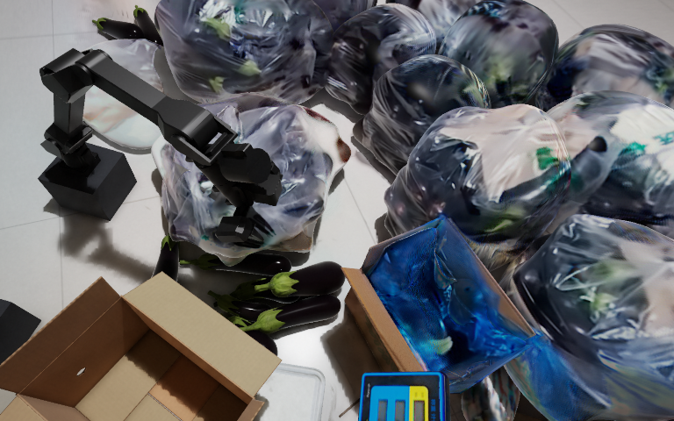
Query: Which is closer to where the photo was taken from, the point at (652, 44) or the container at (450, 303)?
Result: The container at (450, 303).
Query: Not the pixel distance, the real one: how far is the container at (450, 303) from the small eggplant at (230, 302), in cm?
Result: Around 51 cm.
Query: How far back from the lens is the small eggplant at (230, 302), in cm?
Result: Around 92 cm.
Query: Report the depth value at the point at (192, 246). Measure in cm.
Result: Around 104 cm.
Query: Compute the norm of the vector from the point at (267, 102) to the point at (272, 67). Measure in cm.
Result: Around 10 cm.
